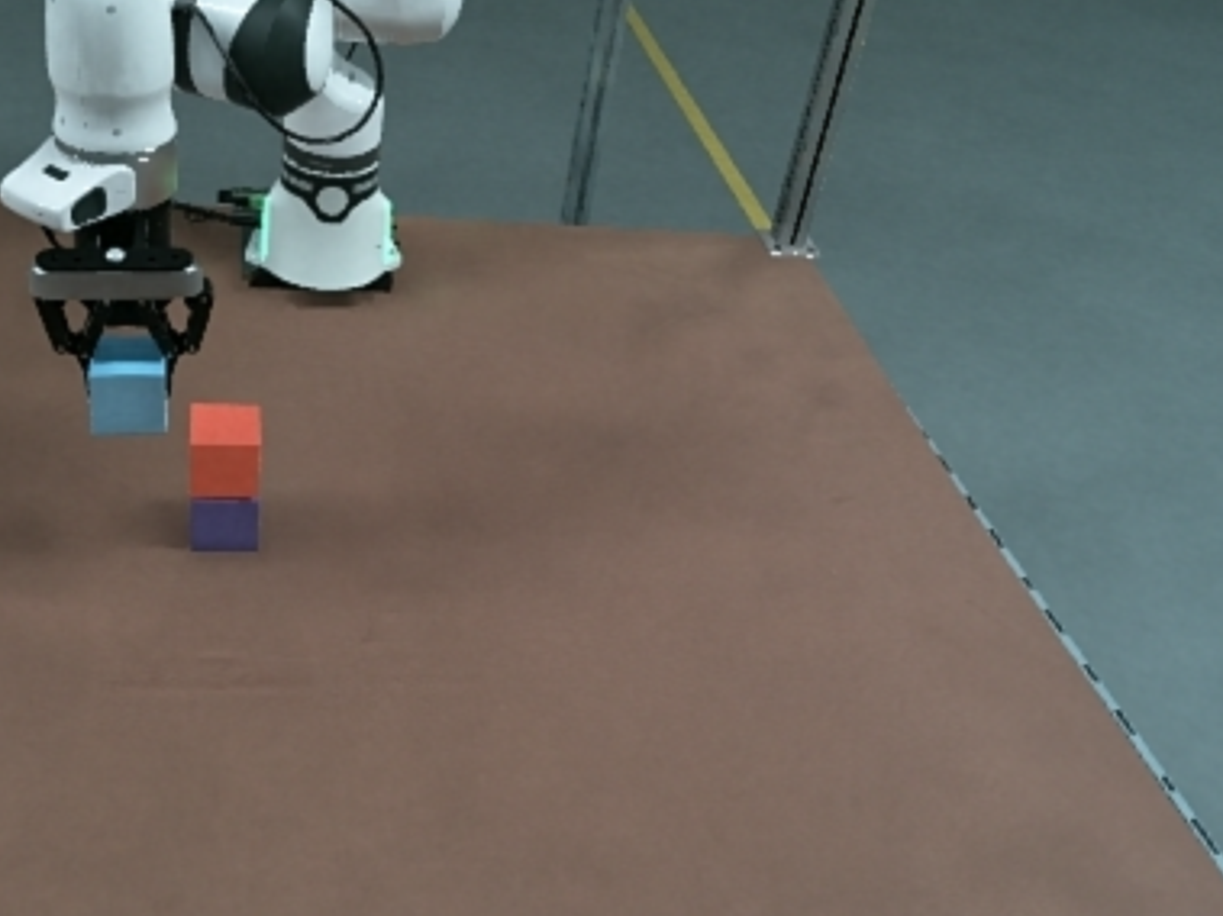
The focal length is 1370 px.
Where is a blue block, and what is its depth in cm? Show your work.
Location: (111, 378)
Edges: (127, 336), (127, 434)
Apparent span = 434 - 336 = 98 px
True span ~ 8.1 cm
Depth = focal length * true span / apparent span = 1370 * 8.1 / 98 = 113.2 cm
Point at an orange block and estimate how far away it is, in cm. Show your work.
Location: (221, 427)
Edges: (225, 403), (225, 496)
Apparent span = 496 - 403 = 93 px
True span ~ 8.4 cm
Depth = focal length * true span / apparent span = 1370 * 8.4 / 93 = 123.7 cm
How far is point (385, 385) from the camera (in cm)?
150.3
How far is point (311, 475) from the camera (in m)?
1.357
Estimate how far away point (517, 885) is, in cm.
98.8
